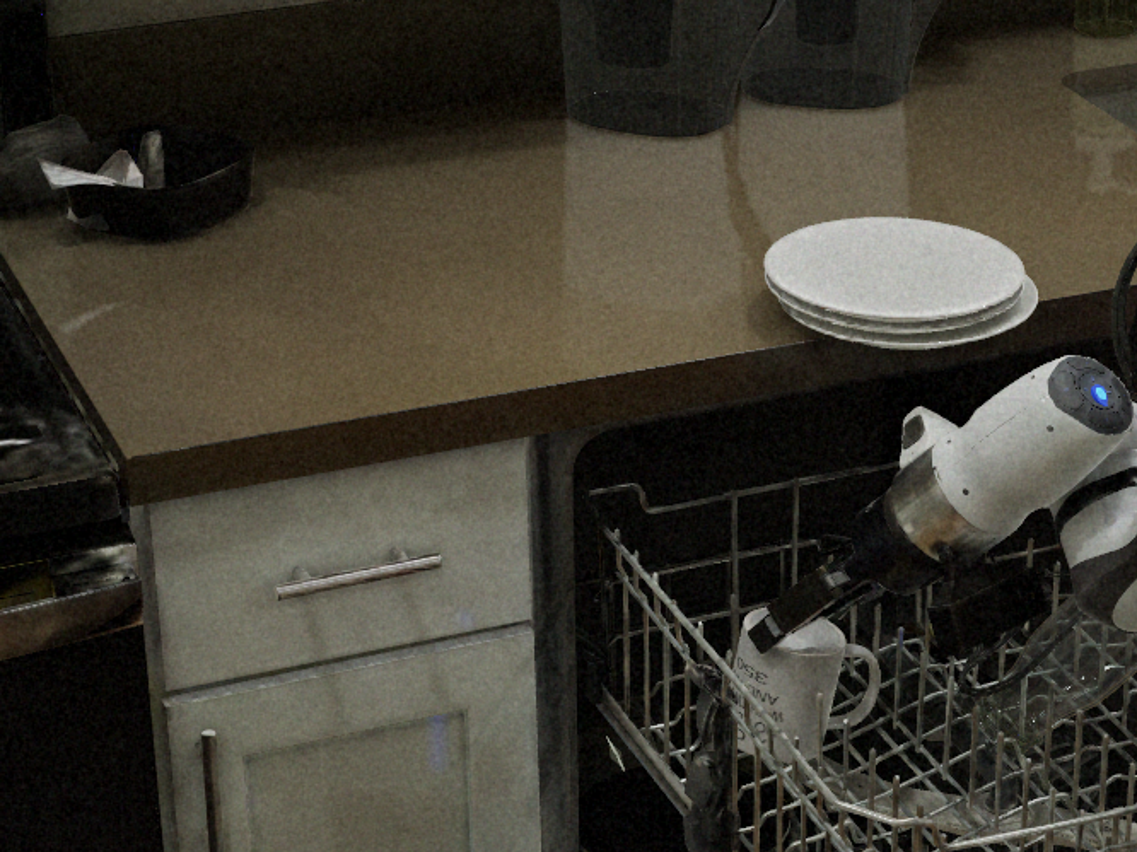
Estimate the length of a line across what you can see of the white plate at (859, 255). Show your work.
Physical size ≈ 20.2 cm
Edges: (764, 269), (1023, 269)
Apparent size = 1023 - 764 = 259 px
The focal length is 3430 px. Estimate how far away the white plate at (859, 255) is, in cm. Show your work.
Depth = focal length × physical size / apparent size = 3430 × 20.2 / 259 = 267.5 cm
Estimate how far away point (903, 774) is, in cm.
330.7
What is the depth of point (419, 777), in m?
2.685
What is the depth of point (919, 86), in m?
3.158
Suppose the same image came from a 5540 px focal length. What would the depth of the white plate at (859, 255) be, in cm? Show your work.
Depth = focal length × physical size / apparent size = 5540 × 20.2 / 259 = 432.1 cm
